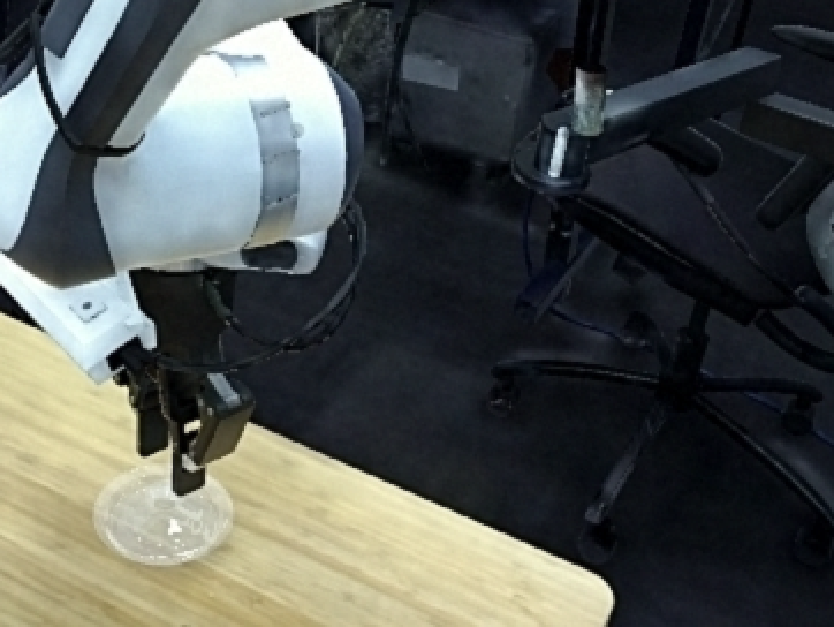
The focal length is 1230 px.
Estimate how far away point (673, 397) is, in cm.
202.7
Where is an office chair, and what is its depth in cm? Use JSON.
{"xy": [786, 238], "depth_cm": 180.1}
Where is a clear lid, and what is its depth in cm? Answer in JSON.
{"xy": [148, 526], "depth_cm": 80.5}
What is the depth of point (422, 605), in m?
0.792
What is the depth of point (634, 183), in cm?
180.7
